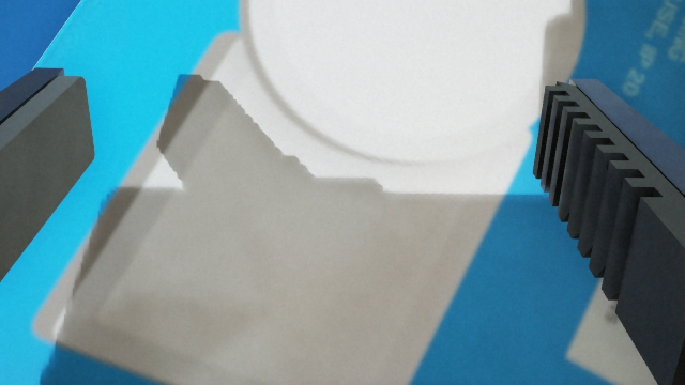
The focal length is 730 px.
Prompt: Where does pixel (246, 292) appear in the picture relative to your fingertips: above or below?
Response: Below.

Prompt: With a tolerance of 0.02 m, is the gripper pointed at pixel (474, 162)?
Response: No.

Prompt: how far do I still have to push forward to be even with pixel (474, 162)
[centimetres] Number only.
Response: 2.3

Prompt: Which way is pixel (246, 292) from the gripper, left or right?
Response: left

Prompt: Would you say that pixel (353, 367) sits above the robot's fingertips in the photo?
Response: No.

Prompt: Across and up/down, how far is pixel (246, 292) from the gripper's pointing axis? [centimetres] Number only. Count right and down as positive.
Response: -1.2, 3.2

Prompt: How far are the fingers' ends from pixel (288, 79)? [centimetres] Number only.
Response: 3.3

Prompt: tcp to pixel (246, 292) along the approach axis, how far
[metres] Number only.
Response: 0.009

